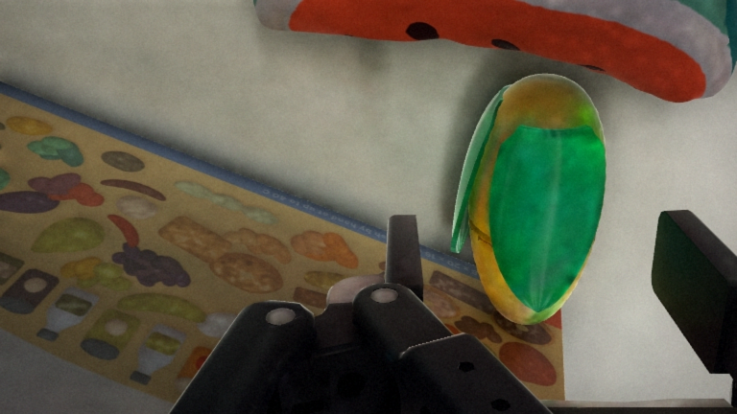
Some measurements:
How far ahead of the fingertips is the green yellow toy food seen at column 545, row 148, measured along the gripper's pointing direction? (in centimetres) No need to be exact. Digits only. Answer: 2
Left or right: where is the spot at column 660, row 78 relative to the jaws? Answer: right
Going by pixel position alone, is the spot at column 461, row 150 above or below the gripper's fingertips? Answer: above
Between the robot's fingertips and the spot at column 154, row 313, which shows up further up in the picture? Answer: the robot's fingertips
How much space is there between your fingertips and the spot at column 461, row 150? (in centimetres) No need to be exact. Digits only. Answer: 6
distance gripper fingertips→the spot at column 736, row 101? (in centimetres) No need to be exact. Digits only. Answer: 8
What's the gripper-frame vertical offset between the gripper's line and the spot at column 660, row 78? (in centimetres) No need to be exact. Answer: up 4
